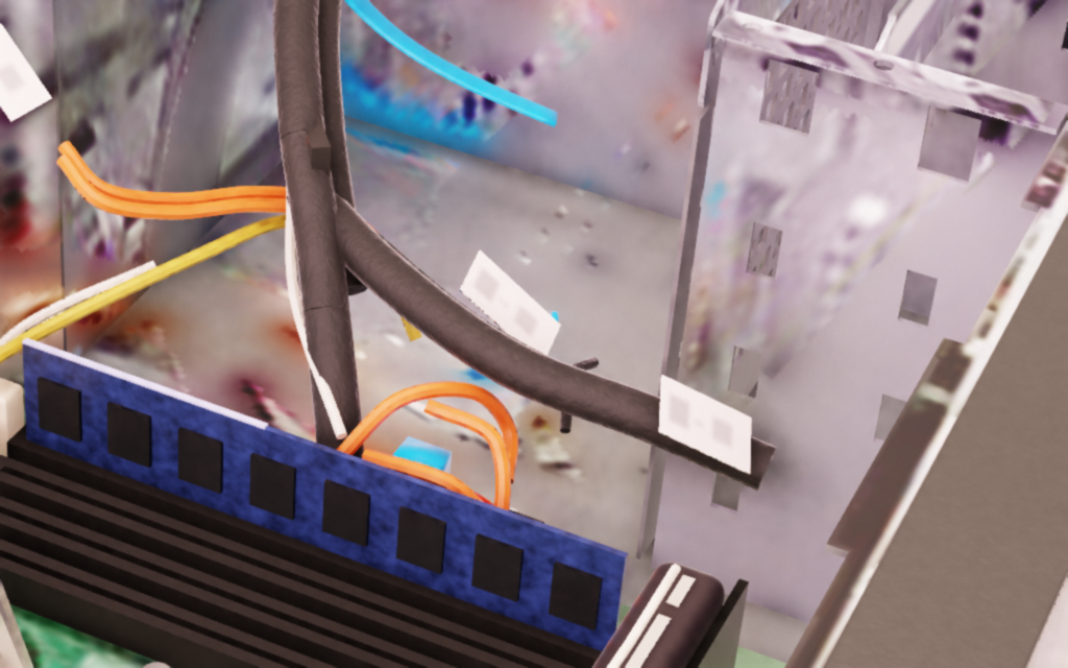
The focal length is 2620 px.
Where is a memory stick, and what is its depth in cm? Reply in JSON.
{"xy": [404, 529], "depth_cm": 52.3}
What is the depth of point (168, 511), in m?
0.546
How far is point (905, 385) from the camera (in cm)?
51.6
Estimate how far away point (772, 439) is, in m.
0.537
